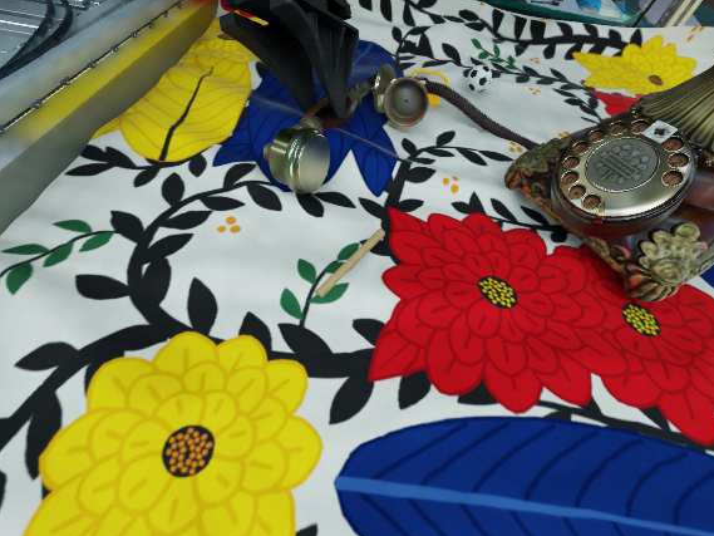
the depth at the wooden stick at (340, 274)? Measure in cm.
Depth: 25.6 centimeters.
Which is at less depth: the rotary phone at (660, 158) or the spot at pixel (223, 73)?
The rotary phone at (660, 158).
Of the spot at pixel (400, 319) and the spot at pixel (262, 206), which one is farther from the camera?
The spot at pixel (262, 206), I'd say.
How distant is the wooden stick at (340, 274) from the spot at pixel (262, 206)? Measure in cm.
Roughly 10.7 centimeters.
What's the distance to the spot at pixel (136, 462) from the camera position? Measure in cm.
Roughly 16.5 centimeters from the viewpoint.
How distant is the spot at pixel (567, 407) from the rotary phone at (660, 158)? Measure in cm.
Approximately 19.3 centimeters.
How far into the scene is the spot at pixel (44, 362), counting from the camera? Measure in cm.
The camera is 19.4 centimeters from the spot at pixel (44, 362).
Where along the depth axis is the spot at pixel (237, 369), counting from the camera? Measure in cm.
About 20.7 centimeters.
